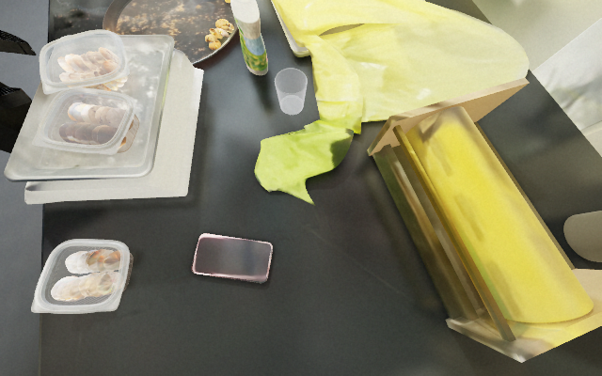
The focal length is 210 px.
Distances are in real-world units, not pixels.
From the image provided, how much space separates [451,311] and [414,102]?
495 millimetres

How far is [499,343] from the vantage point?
0.993 feet

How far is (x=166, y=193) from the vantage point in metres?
0.438

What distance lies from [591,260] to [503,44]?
23.76 inches

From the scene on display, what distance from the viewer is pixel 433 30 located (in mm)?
603

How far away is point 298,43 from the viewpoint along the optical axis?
60.0cm

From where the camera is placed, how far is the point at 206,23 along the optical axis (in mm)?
642

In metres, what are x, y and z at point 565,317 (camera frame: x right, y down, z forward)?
(0.375, 0.183, 0.298)

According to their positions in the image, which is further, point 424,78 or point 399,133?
point 424,78

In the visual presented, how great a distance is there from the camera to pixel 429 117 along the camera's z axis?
15.95 inches

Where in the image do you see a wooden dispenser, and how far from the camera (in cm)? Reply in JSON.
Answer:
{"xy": [393, 144], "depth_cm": 49.5}

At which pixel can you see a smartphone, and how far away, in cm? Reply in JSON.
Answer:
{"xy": [245, 257], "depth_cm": 43.5}

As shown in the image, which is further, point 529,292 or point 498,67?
point 498,67

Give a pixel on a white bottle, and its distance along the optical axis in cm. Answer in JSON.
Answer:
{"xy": [255, 63], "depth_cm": 54.5}

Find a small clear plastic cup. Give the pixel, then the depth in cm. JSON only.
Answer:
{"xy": [293, 100], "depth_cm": 48.7}

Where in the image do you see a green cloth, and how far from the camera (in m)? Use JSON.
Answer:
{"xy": [300, 155], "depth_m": 0.493}

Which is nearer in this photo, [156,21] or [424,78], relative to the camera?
[424,78]

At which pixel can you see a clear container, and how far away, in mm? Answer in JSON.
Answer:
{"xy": [75, 270], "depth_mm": 386}

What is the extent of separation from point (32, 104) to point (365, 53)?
2.437 feet

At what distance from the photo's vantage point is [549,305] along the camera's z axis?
306 mm

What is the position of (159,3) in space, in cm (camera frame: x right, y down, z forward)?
(-44.8, -58.5, 66.6)

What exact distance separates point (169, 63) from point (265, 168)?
29.5cm

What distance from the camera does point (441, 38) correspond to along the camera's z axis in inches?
23.72
